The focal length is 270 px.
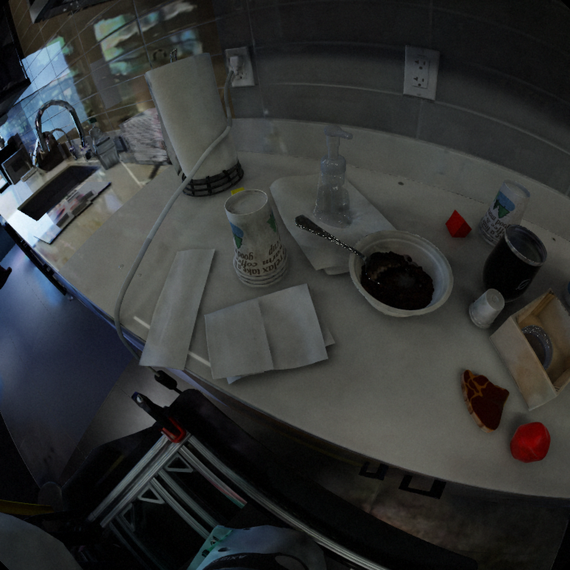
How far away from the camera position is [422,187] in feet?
1.854

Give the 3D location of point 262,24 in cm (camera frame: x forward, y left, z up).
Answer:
(42.9, 5.3, 60.4)

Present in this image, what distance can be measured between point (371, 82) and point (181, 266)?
1.815 ft

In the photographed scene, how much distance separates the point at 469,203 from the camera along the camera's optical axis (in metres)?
0.520

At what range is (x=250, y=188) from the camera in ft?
2.023

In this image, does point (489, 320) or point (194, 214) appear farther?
point (194, 214)

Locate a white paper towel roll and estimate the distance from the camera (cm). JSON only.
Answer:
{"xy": [197, 107], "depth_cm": 45.6}

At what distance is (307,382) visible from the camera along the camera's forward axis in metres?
0.333

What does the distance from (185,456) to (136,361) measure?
1191 mm

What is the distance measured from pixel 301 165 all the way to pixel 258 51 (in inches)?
12.88

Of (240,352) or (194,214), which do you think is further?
(194,214)

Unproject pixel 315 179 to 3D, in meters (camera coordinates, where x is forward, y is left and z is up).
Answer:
(0.586, -0.068, 0.238)

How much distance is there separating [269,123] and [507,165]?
610mm

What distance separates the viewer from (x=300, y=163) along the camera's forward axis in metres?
0.668

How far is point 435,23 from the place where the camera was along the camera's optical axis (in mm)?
289

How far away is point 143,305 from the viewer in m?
0.437

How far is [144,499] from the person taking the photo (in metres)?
0.288

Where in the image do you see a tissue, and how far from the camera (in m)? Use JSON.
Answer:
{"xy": [271, 324], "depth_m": 0.376}

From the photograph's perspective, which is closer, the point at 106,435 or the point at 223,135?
the point at 223,135
